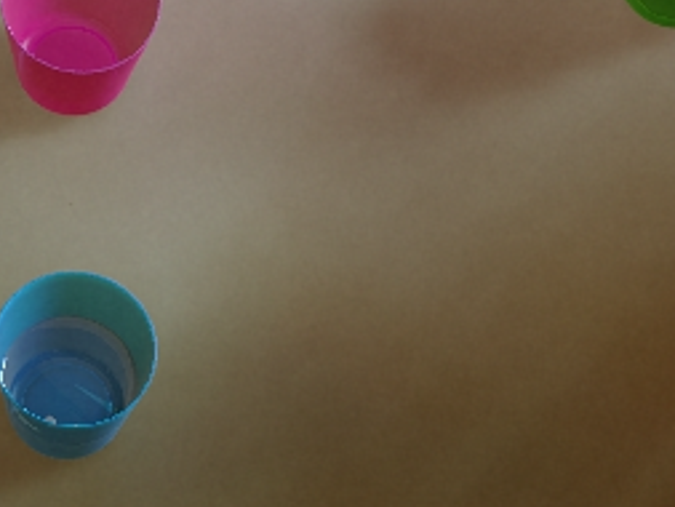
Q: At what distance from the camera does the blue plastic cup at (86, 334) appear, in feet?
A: 7.7 feet.
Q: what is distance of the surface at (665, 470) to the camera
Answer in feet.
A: Its depth is about 7.8 feet.
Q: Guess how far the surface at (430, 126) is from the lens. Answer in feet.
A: 8.0 feet from the camera.
